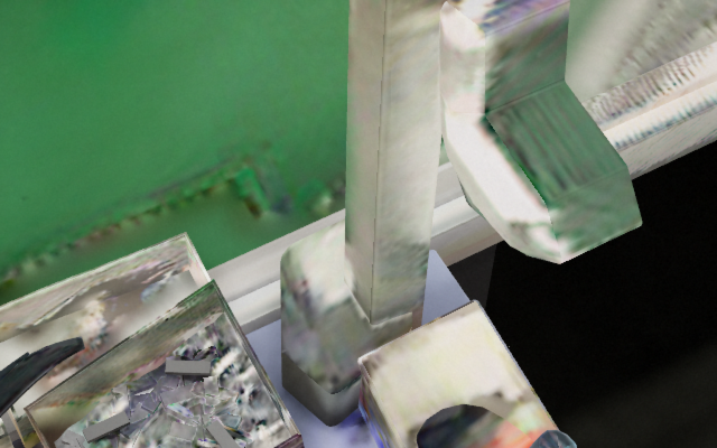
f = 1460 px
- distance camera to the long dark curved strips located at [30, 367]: 83.2 centimeters
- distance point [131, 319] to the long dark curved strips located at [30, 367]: 11.9 centimeters
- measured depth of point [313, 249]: 91.6 centimeters
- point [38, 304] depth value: 91.8 centimeters
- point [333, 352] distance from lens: 87.8 centimeters
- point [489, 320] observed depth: 89.1 centimeters
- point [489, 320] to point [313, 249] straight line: 11.9 centimeters
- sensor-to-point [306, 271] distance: 90.6 centimeters
